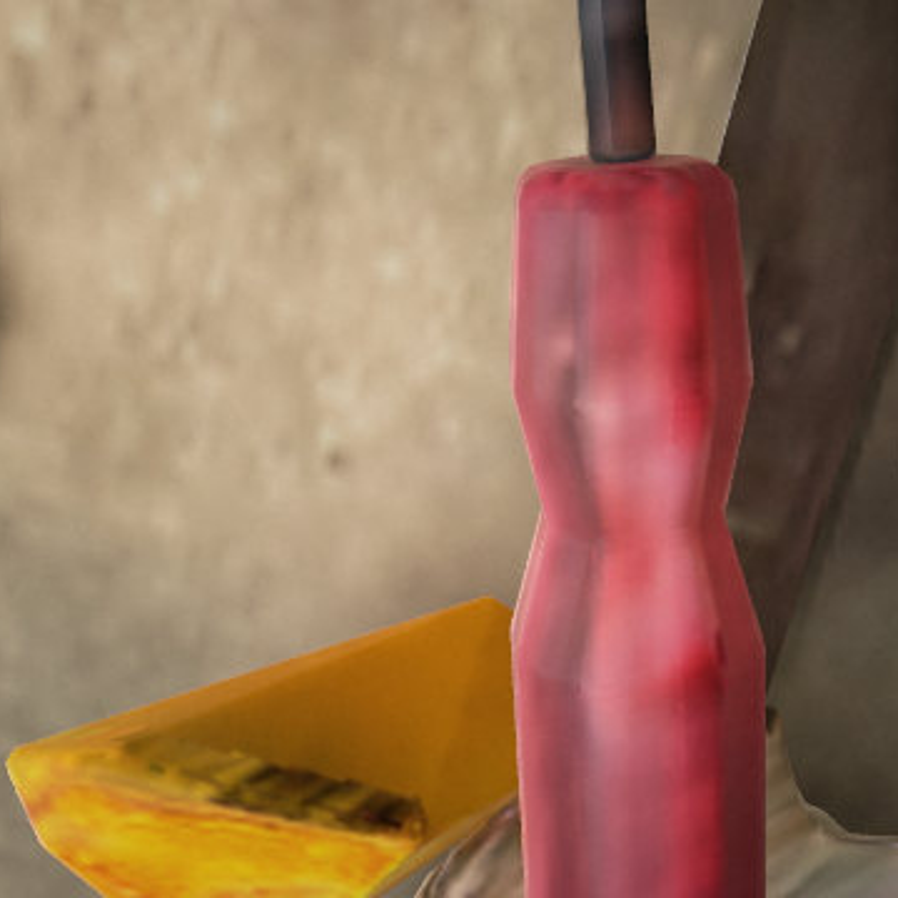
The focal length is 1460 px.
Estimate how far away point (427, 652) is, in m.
0.257
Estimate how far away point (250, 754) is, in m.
0.232
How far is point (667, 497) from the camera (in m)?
0.122
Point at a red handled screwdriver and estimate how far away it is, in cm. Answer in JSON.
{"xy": [644, 452], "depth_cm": 12.0}
